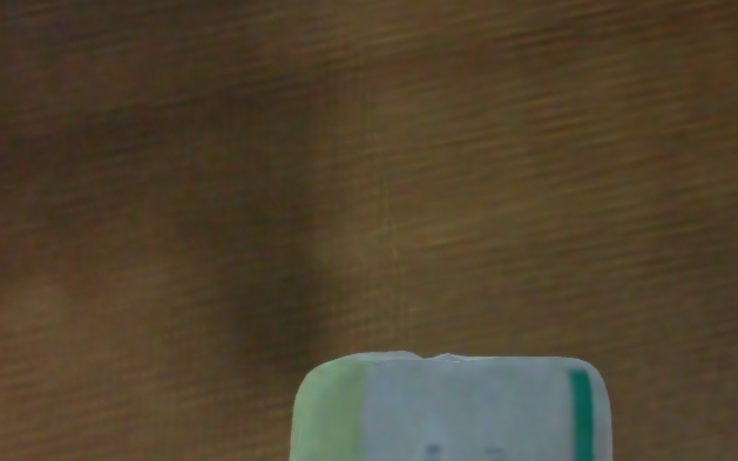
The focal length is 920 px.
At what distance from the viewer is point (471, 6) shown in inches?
9.13

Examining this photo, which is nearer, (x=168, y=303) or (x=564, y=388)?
(x=564, y=388)

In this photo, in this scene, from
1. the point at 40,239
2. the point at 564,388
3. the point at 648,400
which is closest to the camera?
the point at 564,388

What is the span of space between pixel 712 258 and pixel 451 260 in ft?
0.202

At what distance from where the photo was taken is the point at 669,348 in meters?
0.206

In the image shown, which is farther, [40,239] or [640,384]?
[40,239]

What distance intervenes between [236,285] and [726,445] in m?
0.119

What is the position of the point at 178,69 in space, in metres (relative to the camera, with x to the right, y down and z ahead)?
(-0.047, -0.040, 0.237)

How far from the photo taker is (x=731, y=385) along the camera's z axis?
20.3cm

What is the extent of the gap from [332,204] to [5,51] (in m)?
0.093

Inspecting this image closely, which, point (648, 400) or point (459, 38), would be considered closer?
point (648, 400)

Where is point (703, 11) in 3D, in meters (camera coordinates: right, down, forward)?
(0.083, -0.055, 0.225)

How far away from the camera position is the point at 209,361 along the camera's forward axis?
0.715ft

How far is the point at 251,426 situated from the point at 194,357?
0.070 ft

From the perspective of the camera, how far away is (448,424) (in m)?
0.068

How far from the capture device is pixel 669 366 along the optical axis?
0.673 ft

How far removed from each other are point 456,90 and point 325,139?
0.034 m

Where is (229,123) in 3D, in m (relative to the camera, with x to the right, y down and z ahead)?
(-0.034, -0.026, 0.232)

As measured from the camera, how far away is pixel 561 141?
0.725ft

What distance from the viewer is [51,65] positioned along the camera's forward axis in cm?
24.1

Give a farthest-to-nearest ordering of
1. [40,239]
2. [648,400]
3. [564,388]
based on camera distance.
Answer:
1. [40,239]
2. [648,400]
3. [564,388]

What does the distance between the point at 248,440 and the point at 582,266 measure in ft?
0.286

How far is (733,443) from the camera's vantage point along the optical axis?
7.85 inches
